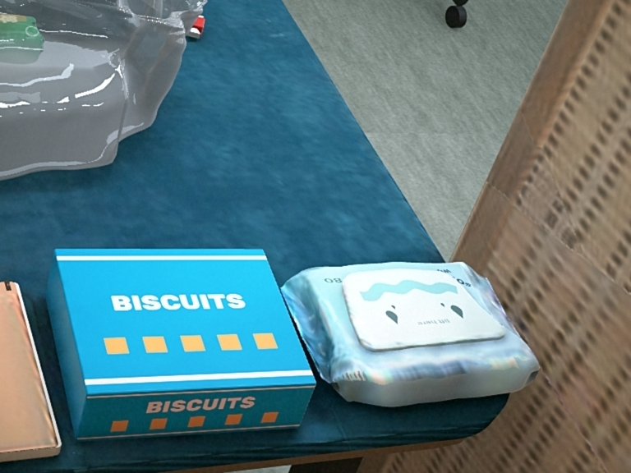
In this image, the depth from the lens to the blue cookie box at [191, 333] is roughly 843 mm.
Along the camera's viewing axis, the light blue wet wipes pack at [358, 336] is 887 mm out.
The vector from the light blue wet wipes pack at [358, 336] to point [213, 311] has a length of 107 mm.
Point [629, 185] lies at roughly 917 mm from the camera.
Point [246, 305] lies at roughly 881 mm from the camera.
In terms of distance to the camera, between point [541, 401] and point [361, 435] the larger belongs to point [541, 401].
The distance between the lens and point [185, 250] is 908 mm.
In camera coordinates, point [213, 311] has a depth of 866 mm.
